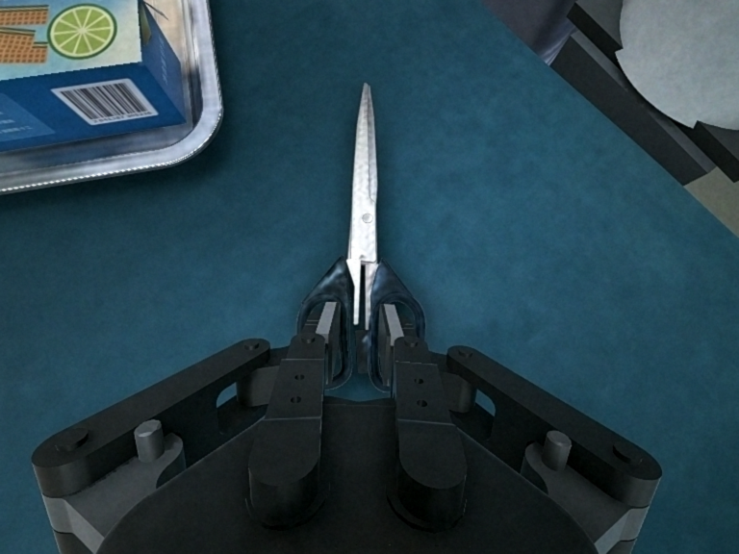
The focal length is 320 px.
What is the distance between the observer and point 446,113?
21.7 cm

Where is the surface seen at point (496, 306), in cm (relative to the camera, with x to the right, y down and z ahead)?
(7.5, 1.7, 18.8)

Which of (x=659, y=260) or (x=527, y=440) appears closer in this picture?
(x=527, y=440)

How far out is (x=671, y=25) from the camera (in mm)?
200

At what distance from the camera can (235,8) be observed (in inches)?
9.05

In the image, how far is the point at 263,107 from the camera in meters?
0.212

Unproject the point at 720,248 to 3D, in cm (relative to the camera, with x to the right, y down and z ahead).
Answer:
(22.4, -1.8, 20.3)

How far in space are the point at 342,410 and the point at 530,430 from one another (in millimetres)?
49

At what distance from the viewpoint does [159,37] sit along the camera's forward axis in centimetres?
18.6

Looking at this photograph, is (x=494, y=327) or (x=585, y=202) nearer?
(x=494, y=327)

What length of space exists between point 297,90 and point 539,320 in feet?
0.704

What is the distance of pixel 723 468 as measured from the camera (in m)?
0.172

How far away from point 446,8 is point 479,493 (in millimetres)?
304

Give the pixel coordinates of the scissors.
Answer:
[376,278]

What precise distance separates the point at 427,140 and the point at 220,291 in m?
0.161

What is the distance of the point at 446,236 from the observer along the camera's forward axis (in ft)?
0.644

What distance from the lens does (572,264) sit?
0.196m
